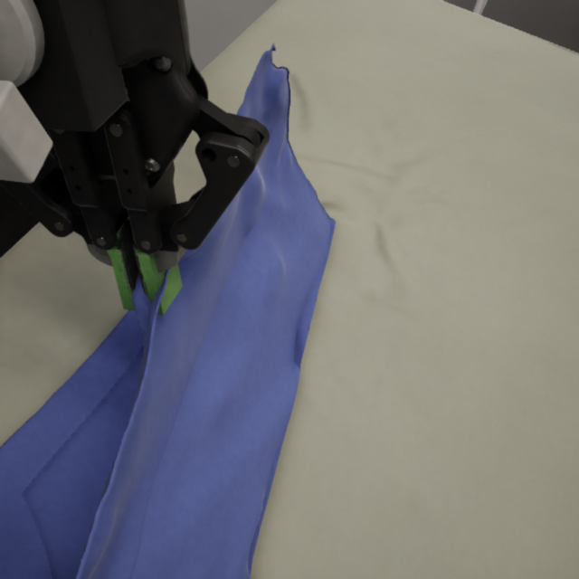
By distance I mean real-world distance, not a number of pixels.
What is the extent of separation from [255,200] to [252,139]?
0.237 m

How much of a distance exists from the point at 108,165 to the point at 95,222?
3.0 cm

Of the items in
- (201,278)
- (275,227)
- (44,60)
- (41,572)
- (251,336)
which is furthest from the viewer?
(275,227)

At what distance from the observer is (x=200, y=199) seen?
0.250m

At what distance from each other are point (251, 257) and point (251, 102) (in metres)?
0.128

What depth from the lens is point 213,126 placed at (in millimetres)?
238

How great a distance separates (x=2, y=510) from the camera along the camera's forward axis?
1.419 feet

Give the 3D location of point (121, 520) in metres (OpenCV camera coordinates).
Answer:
(-0.084, 0.115, 0.305)

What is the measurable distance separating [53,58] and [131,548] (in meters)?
0.241

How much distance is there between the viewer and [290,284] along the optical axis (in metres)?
0.565

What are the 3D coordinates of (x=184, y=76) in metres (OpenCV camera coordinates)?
(-0.039, -0.079, 0.226)

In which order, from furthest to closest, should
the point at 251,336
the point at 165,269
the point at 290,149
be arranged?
the point at 290,149
the point at 251,336
the point at 165,269

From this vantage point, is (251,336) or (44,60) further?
(251,336)

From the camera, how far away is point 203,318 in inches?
15.98

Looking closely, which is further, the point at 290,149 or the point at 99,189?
the point at 290,149

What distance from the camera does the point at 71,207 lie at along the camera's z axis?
0.909ft

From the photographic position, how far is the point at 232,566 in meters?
0.413

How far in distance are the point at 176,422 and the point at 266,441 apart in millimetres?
122

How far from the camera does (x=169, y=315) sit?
32.8cm

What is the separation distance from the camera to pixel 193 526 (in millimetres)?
373

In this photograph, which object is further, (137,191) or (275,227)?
(275,227)

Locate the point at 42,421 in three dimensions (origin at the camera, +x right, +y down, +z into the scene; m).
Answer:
(-0.195, 0.104, 0.482)

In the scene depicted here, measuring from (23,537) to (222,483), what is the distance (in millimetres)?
146
